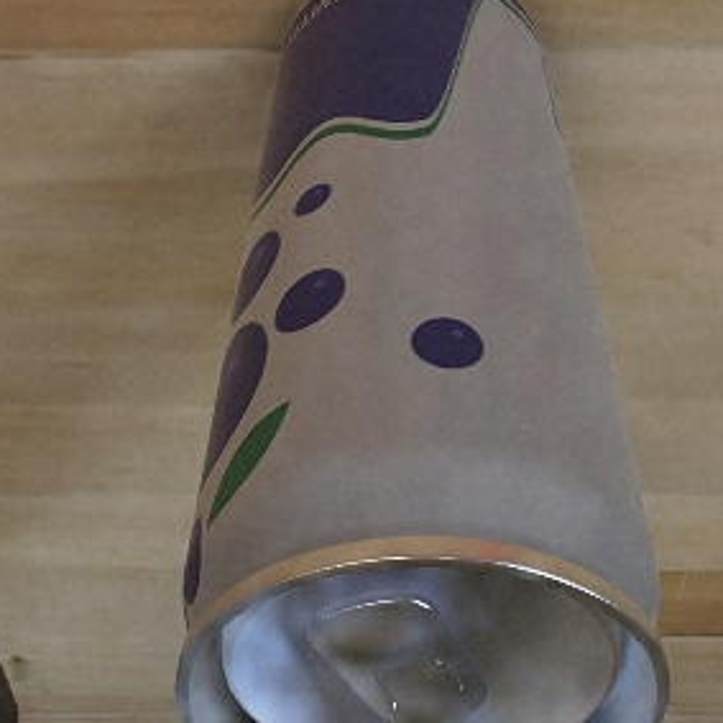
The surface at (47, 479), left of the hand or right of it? Going by the photo, left.
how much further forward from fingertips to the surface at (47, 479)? Approximately 11.9 centimetres.
